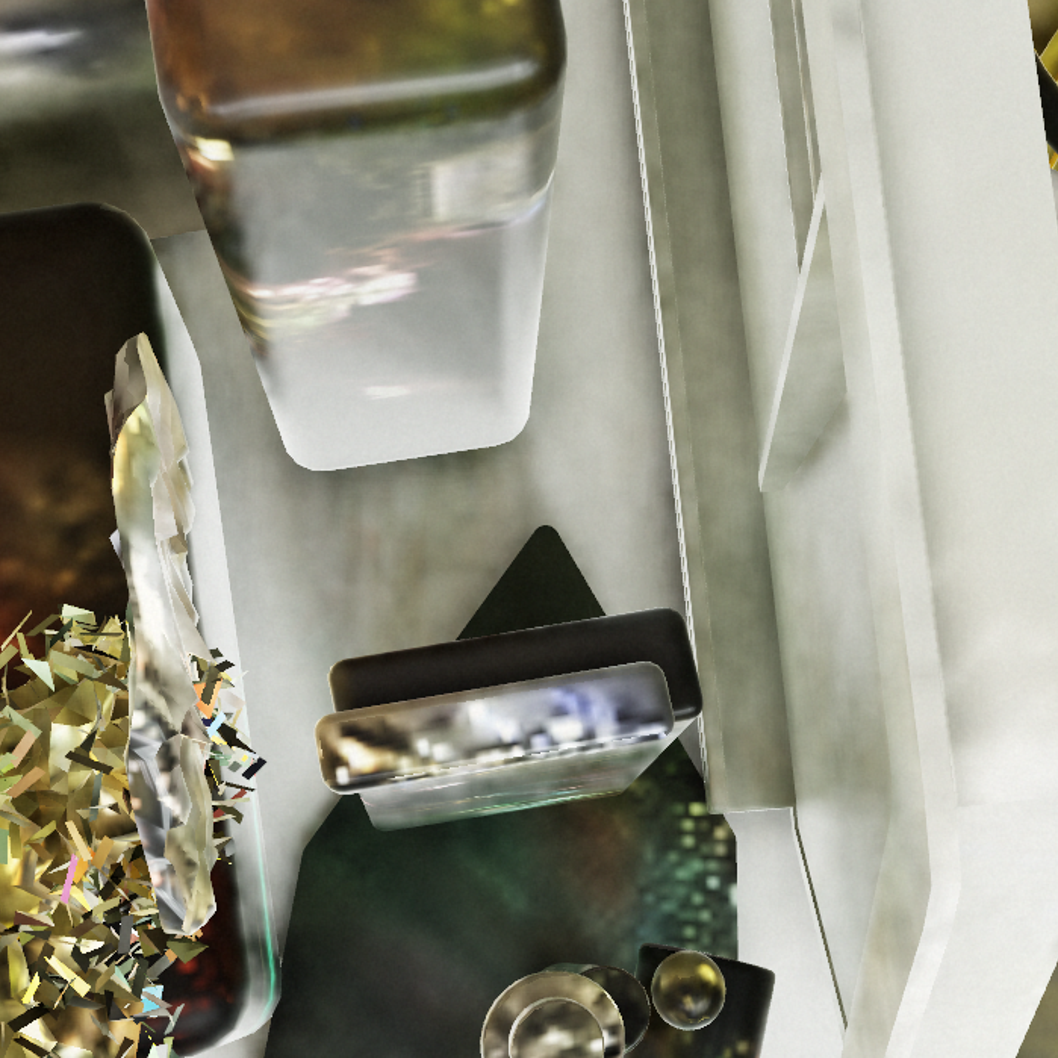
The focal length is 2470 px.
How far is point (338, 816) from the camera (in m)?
0.368
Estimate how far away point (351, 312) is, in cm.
28.7
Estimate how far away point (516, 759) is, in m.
0.244
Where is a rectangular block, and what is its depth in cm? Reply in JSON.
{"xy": [401, 330], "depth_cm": 29.9}
